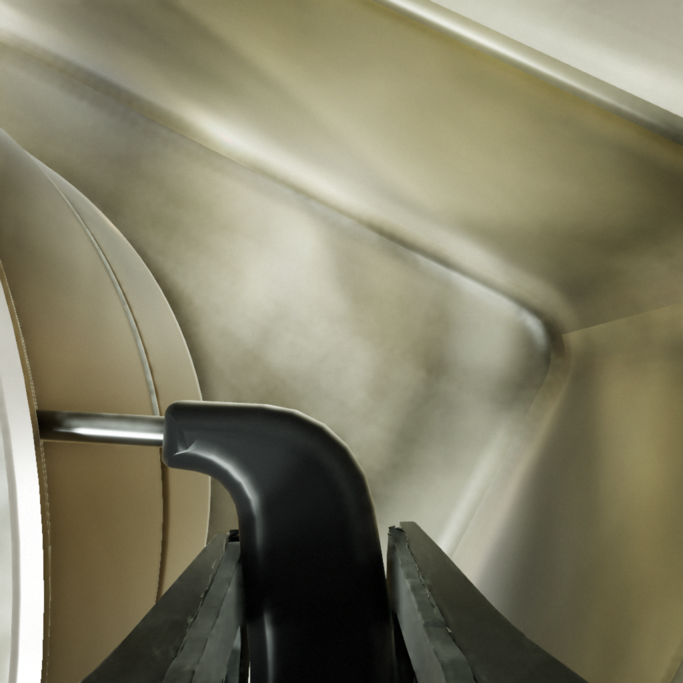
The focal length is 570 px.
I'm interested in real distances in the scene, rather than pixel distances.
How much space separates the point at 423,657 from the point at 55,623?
7.0 centimetres

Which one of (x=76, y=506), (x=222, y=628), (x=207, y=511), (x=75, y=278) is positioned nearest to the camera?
(x=222, y=628)

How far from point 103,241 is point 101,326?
53 millimetres

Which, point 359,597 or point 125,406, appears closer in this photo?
point 359,597

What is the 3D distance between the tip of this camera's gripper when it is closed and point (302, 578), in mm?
16

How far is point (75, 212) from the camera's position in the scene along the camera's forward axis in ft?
0.539

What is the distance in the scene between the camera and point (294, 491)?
0.262 ft

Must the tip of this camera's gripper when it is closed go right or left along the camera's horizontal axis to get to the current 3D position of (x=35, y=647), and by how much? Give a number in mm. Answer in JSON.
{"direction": "left", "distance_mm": 38}

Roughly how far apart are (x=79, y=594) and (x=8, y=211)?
0.251ft

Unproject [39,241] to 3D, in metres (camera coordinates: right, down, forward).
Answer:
(-0.065, -0.022, 0.122)

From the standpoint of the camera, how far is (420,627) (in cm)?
6.3

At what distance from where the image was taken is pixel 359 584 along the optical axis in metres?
0.078

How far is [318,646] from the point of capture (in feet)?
0.255

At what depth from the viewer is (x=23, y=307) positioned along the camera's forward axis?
0.104m

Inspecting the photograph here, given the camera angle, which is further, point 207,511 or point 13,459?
point 207,511

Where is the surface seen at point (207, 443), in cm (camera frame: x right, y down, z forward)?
(-1.9, 1.5, 8.1)

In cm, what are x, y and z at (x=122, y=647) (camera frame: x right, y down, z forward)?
(-2.3, 3.2, 6.0)

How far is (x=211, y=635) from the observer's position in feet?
0.204

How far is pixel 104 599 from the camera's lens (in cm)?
11.7

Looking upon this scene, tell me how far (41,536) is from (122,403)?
0.190 ft

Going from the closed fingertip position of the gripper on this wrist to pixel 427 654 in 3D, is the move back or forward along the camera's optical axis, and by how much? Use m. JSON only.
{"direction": "back", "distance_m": 0.035}

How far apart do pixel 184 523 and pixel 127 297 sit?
7.1 cm

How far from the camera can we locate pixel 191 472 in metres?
0.184

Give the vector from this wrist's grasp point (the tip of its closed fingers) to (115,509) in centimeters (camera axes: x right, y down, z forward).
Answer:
(-4.5, 0.0, 2.8)

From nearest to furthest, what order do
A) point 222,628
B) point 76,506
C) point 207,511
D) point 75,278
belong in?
1. point 222,628
2. point 76,506
3. point 75,278
4. point 207,511

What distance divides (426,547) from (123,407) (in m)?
0.083

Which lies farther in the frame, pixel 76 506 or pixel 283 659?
pixel 76 506
